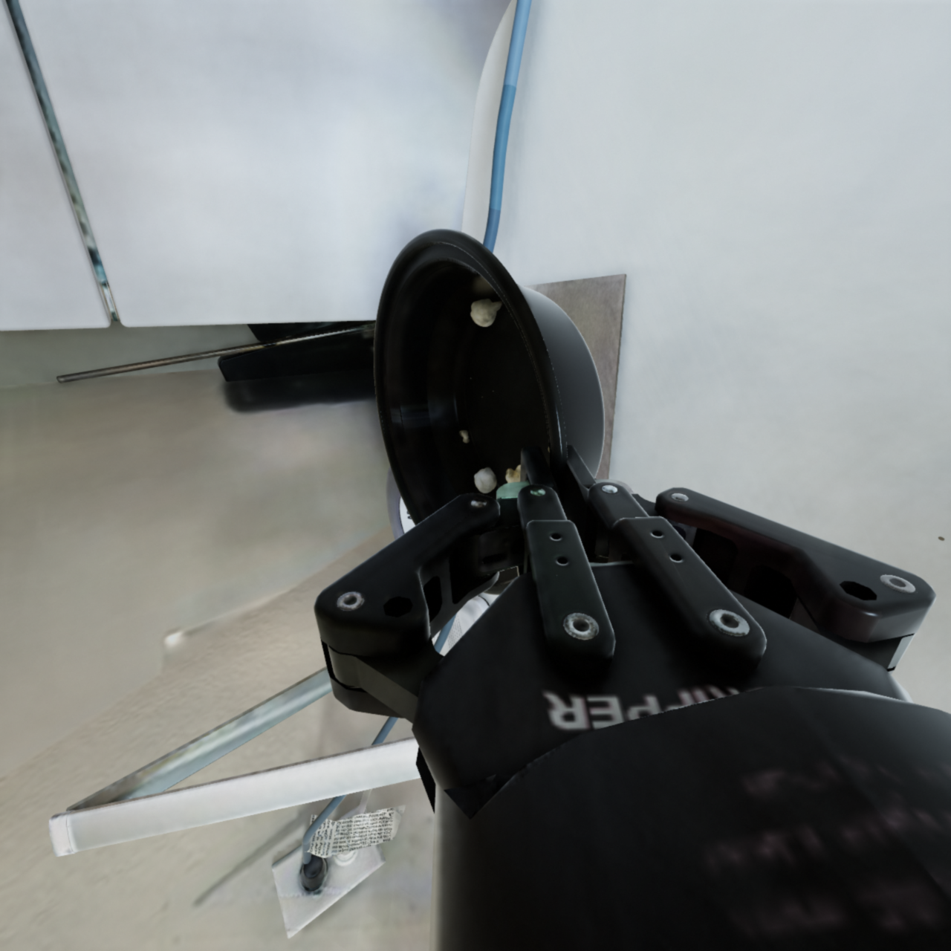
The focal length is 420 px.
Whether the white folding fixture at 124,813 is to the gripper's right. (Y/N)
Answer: N
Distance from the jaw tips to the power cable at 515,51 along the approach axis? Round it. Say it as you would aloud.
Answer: Seven inches
